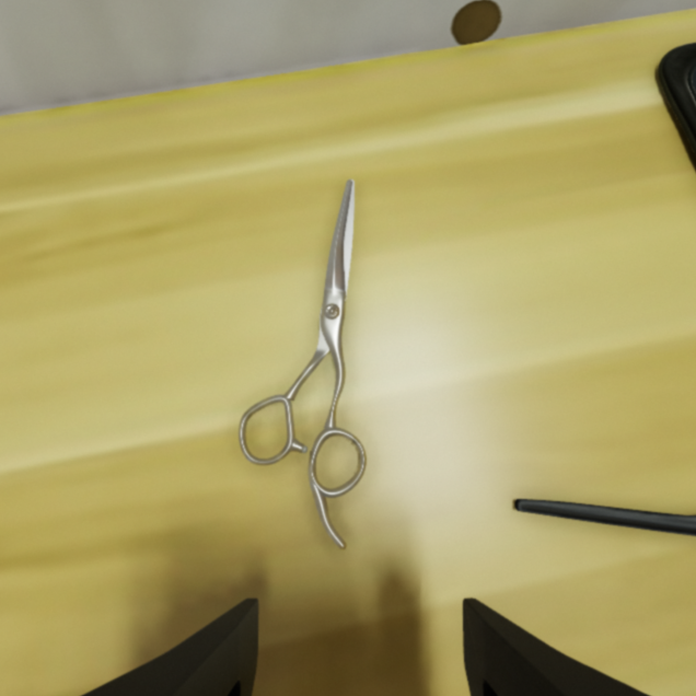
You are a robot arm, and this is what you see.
Prompt: Could you estimate how far the silver scissors at (326, 339) is from the camera in centimeters? Return JSON.
Response: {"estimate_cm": 19.5}

Prompt: What distance separates the spot at (395, 104) from the camera in centimeters? Return JSON.
Response: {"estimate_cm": 22.4}

Prompt: what is distance of the spot at (262, 370) to the camera
Report lengths in centimeters. Return JSON.
Response: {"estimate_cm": 19.9}

Prompt: Report the depth value at the spot at (521, 162). Report lengths in centimeters. Return JSON.
Response: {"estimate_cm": 21.6}

